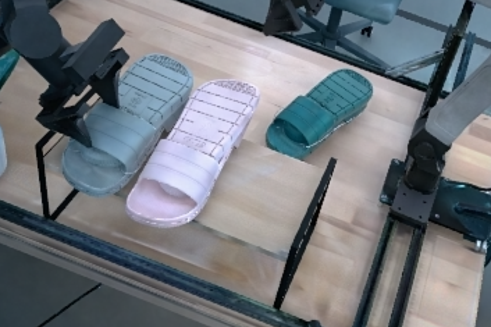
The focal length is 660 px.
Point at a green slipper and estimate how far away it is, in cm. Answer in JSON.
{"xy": [306, 116], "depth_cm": 130.1}
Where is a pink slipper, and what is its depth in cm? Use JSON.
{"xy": [164, 163], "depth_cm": 94.4}
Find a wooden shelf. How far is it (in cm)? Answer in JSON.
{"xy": [273, 191], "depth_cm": 102.9}
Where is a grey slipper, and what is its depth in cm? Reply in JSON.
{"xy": [111, 134], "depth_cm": 95.8}
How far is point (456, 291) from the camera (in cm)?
115.6
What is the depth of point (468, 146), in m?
1.44
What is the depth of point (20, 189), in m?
1.11
